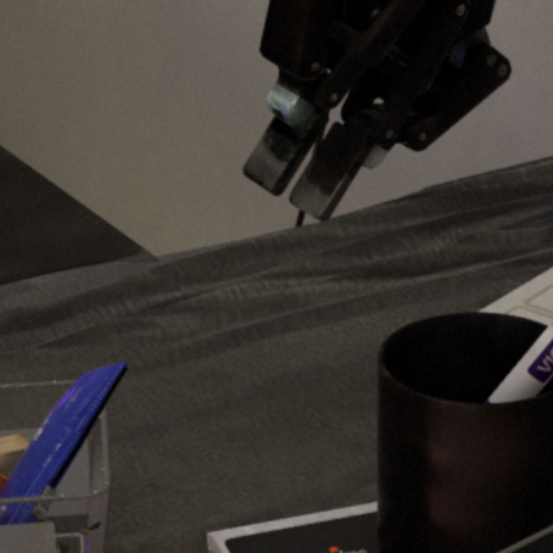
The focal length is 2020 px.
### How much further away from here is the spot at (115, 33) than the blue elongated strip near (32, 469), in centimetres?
Around 129.8 centimeters deeper.

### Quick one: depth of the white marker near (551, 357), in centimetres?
The depth is 81.4 centimeters.

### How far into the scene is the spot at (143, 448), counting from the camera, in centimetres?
It's about 99.8 centimeters away.

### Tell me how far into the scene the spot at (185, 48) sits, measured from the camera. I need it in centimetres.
Approximately 202.8 centimeters.

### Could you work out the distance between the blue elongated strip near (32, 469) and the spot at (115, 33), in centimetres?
It's about 134.4 centimeters.

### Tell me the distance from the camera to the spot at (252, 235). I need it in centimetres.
199.6 centimeters or so.

